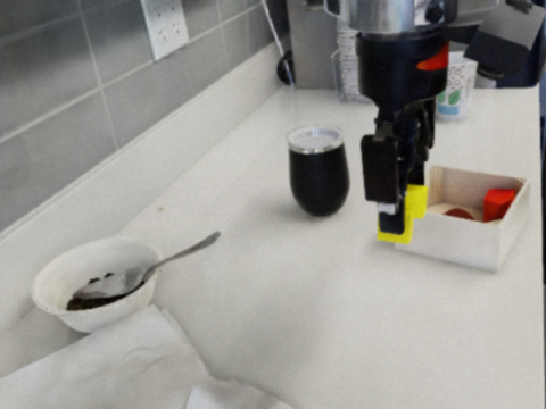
<question>Which of the black tumbler at pixel (328, 194) and the point at (534, 13) is at the greater distance from the camera?</question>
<answer>the black tumbler at pixel (328, 194)</answer>
<question>Which of the tumbler lid at pixel (305, 140) and the point at (225, 292) is at the greater distance from the camera?</question>
<answer>the tumbler lid at pixel (305, 140)</answer>
<question>Which of the point at (511, 61) and the point at (77, 264) is at the greater distance from the camera?</question>
<answer>the point at (77, 264)</answer>
<question>Which of the point at (540, 390) and the point at (501, 292) is at the greater distance from the camera?</question>
<answer>the point at (501, 292)</answer>
<question>I'd like the distance from the camera to the point at (329, 215).</question>
<answer>approx. 831 millimeters</answer>
